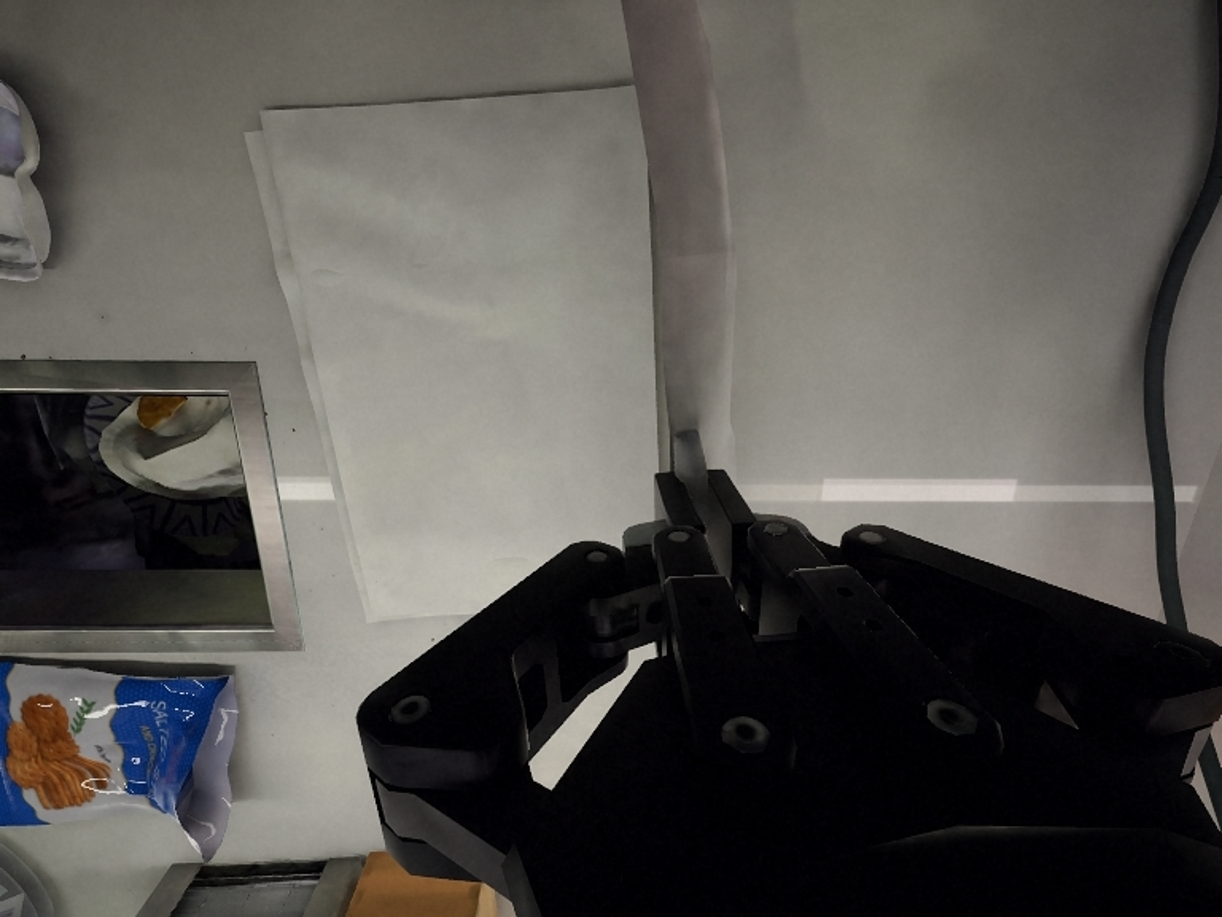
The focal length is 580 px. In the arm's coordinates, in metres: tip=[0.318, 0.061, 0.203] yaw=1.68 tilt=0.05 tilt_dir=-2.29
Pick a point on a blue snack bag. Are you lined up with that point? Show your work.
Blue snack bag: at (174, 763)
Spot straight below the gripper: (643, 392)
Gap right in the image ~ -0.298 m
Gap up in the image ~ -0.217 m
Image right, in the arm's axes = (cos(yaw), sin(yaw)) = (cos(1.68), sin(1.68)) = (-0.109, 0.994)
Image up, in the arm's axes = (-sin(yaw), cos(yaw)) = (-0.994, -0.109)
Move = gap right * image right + gap up * image up = -0.298 * (-0.109, 0.994) + (-0.217) * (-0.994, -0.109) = (0.248, -0.273) m
Target = tip + move = (0.318, 0.061) + (0.248, -0.273) = (0.566, -0.212) m
Length of the move = sqrt(0.248**2 + (-0.273)**2) = 0.369 m
Lined up (within 0.02 m)? 0.369 >= 0.02, so no
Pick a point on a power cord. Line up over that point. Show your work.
Power cord: at (1167, 561)
Spot straight below the gripper: (643, 392)
Gap right in the image ~ 0.291 m
Gap up in the image ~ -0.099 m
Image right, in the arm's axes = (cos(yaw), sin(yaw)) = (cos(1.68), sin(1.68)) = (-0.109, 0.994)
Image up, in the arm's axes = (-sin(yaw), cos(yaw)) = (-0.994, -0.109)
Move = gap right * image right + gap up * image up = 0.291 * (-0.109, 0.994) + (-0.099) * (-0.994, -0.109) = (0.067, 0.300) m
Target = tip + move = (0.318, 0.061) + (0.067, 0.300) = (0.385, 0.361) m
Length of the move = sqrt(0.067**2 + 0.300**2) = 0.307 m
Lined up to begin with (within 0.02 m)? 0.307 >= 0.02, so no
